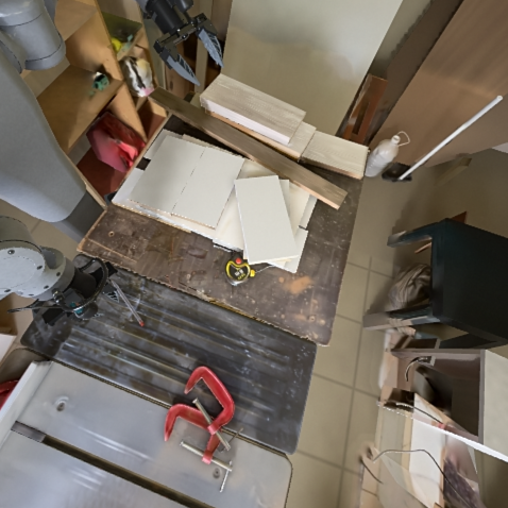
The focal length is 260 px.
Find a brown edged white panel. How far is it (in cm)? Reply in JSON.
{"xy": [220, 171], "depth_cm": 76.8}
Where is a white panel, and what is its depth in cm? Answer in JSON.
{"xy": [266, 207], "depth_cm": 71.1}
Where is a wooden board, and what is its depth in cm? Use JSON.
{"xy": [239, 96], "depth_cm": 82.5}
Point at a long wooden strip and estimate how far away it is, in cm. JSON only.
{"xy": [167, 100], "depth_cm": 86.7}
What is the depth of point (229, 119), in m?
0.830
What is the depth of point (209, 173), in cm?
76.2
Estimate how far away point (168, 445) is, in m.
0.542
